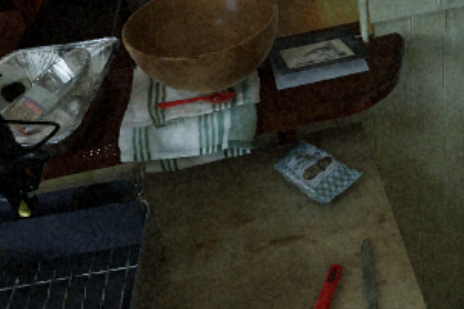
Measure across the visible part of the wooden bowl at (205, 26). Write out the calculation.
Actual size ≈ 25.6 cm
Opposite edges: (131, 56), (277, 20)
Apparent size = √((277 - 131)² + (56 - 20)²) = 150 px
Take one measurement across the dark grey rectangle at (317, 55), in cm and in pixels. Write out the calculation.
Actual size ≈ 17.2 cm
Opposite edges: (272, 66), (360, 46)
Apparent size = √((360 - 272)² + (66 - 46)²) = 90 px
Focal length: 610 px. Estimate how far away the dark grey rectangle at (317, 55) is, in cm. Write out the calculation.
Distance from the camera = focal length · actual size / apparent size = 610 · 17.2 / 90 = 116.6 cm
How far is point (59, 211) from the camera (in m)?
1.00
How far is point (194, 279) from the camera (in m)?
1.00
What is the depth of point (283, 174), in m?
1.13
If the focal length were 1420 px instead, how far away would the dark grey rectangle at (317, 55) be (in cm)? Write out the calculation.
Distance from the camera = focal length · actual size / apparent size = 1420 · 17.2 / 90 = 271.4 cm
